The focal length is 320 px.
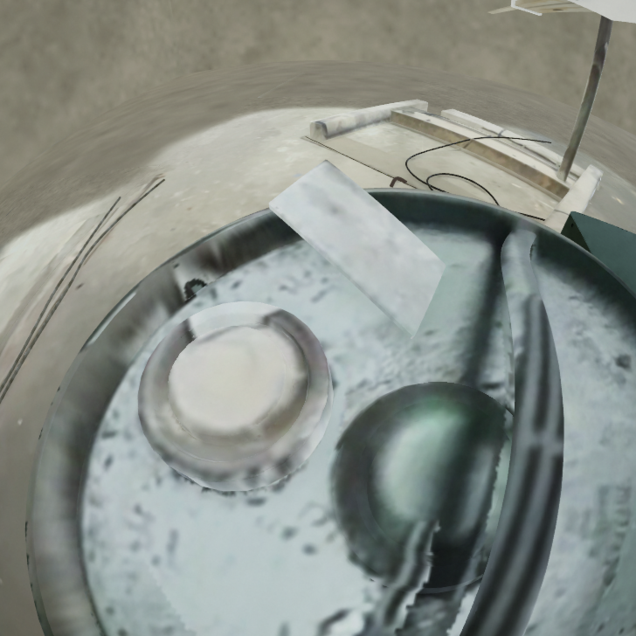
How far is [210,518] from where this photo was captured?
0.280 feet

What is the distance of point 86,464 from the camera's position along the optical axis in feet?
0.31

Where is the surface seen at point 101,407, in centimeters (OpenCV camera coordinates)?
(-8.9, 3.7, 10.9)

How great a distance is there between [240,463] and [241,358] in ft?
0.11

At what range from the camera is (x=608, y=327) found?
0.396 feet

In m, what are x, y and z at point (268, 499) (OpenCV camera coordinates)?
(-0.016, 0.057, 0.090)

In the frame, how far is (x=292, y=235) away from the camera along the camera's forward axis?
0.16 m

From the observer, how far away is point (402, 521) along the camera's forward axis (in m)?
0.09

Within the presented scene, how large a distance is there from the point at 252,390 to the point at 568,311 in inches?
5.94

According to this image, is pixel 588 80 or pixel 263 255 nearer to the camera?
pixel 263 255

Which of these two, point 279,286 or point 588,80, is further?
point 588,80

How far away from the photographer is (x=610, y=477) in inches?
3.07

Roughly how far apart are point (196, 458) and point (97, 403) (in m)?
0.06

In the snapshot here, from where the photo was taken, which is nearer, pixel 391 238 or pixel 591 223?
pixel 391 238

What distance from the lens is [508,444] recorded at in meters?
0.09

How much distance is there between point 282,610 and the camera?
6.7 cm

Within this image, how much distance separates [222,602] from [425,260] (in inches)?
5.92

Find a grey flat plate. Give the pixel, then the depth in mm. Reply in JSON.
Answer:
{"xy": [350, 247], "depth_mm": 136}
